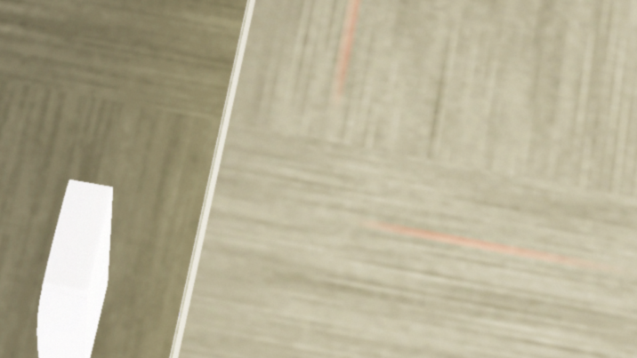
Need to know the nearer one: pixel (171, 201) or the white rectangular box near (75, 252). Reply in plain English.
Answer:
That would be the white rectangular box near (75, 252).
Pixel (57, 297) closer than 0.7 meters to the lens? True or false?
Answer:
False.
Estimate depth: pixel (3, 44). Answer in m. Reply in plain English.
Answer:
Its depth is about 3.09 meters.
Less than 1 meter from the camera: is that where pixel (550, 199) is? True or false?
Answer:
False.
How far back from the lens is pixel (597, 284), in m? Reply in plain English.
Answer:
Approximately 3.00 meters.
How much distance separates the camera from pixel (50, 171), in m? Reply in plain English.
Answer:
3.01 meters, roughly.
camera to pixel (457, 0) distance pls
Answer in m. Reply in plain English.
Answer:
Estimated at 3.18 meters.
